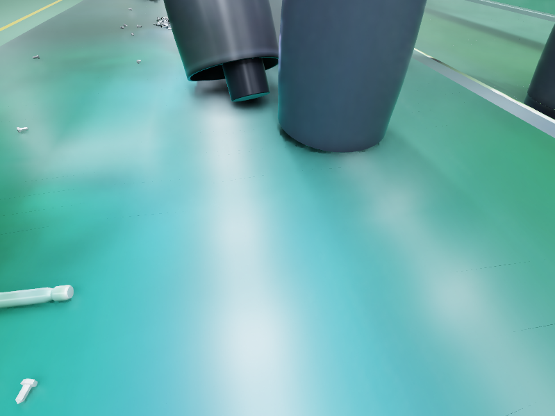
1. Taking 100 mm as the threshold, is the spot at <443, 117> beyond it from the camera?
Yep.
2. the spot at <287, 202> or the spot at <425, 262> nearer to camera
The spot at <425, 262>.
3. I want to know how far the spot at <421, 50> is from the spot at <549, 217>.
Roughly 327 mm.
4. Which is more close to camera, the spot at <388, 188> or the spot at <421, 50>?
The spot at <388, 188>.
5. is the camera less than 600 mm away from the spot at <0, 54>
Yep.
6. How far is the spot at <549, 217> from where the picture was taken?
Roughly 140 mm.
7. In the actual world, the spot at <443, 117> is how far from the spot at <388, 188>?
Roughly 105 mm.
